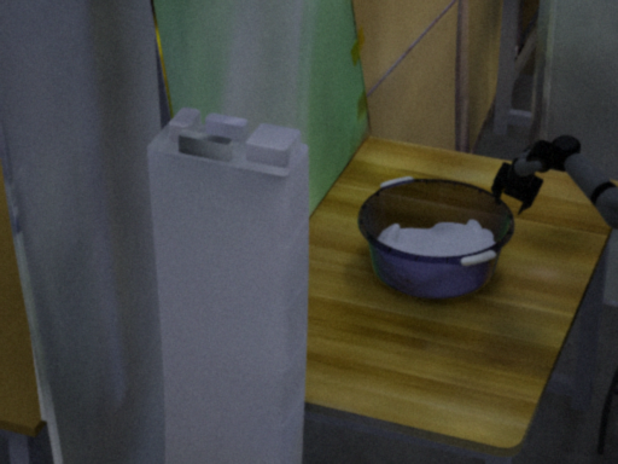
[INFO] lens-to-pixel (397, 242) distance: 14 feet.
[INFO] sensor-to-pixel (174, 280) distance: 12 feet.
[INFO] pixel (209, 180) depth (from camera): 11 feet.
[INFO] pixel (604, 410)/pixel (232, 35) closer to camera: Pixel (232, 35).
[INFO] pixel (181, 419) camera distance: 13 feet.
